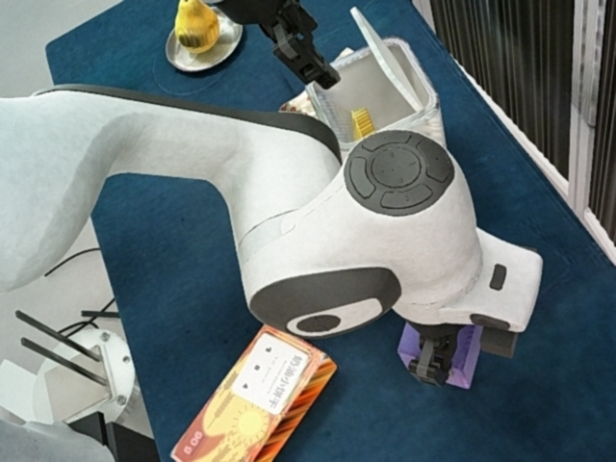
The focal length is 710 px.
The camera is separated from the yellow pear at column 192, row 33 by 115 cm.
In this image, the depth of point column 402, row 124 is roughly 81 cm.
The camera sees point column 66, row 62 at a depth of 131 cm.
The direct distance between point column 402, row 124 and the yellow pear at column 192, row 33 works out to 49 cm.
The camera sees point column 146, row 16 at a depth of 130 cm.
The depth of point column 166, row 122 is 48 cm.
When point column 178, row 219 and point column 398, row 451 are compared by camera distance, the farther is point column 178, row 219.
